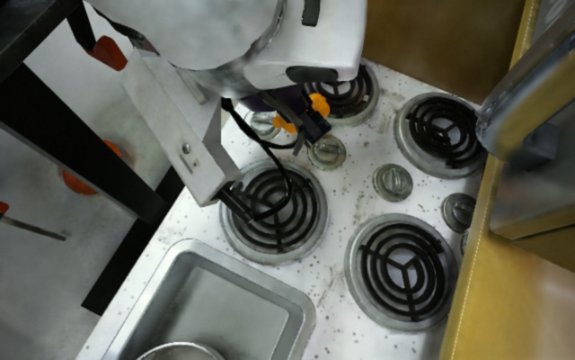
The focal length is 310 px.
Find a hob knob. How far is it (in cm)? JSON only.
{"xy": [400, 181], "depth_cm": 39.2}
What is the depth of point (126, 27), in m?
0.380
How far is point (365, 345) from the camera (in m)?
0.341
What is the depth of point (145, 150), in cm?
102.2
